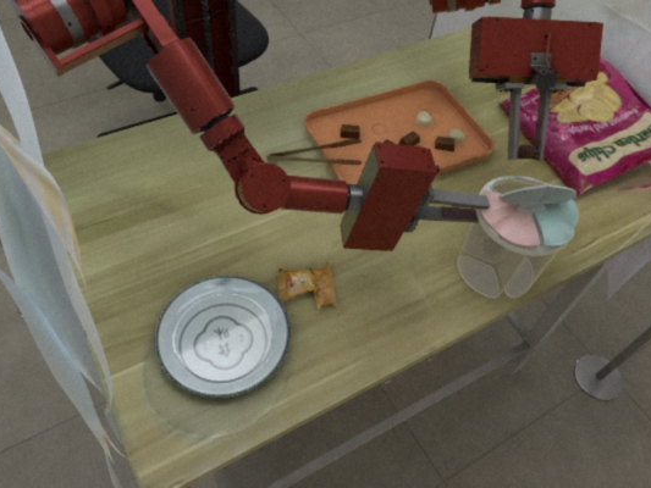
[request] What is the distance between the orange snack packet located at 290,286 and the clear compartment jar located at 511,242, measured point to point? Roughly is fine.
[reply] approx 31 cm
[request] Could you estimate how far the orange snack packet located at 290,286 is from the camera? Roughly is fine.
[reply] Looks like 83 cm.
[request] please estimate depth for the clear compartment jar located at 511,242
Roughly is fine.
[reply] Looks like 74 cm.
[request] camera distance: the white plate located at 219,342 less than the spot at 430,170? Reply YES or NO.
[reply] NO
